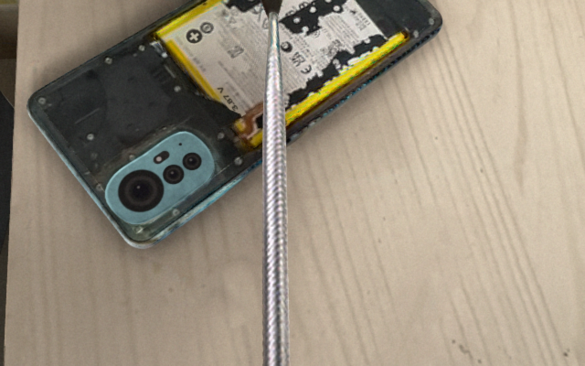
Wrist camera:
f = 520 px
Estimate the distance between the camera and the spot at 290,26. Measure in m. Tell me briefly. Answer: About 0.220m.
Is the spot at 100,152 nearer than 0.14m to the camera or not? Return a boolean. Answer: false
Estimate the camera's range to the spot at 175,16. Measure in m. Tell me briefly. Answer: Approximately 0.215m.
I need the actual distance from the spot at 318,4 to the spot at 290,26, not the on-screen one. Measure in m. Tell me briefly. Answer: The distance is about 0.018m.
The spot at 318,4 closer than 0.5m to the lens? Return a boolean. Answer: true
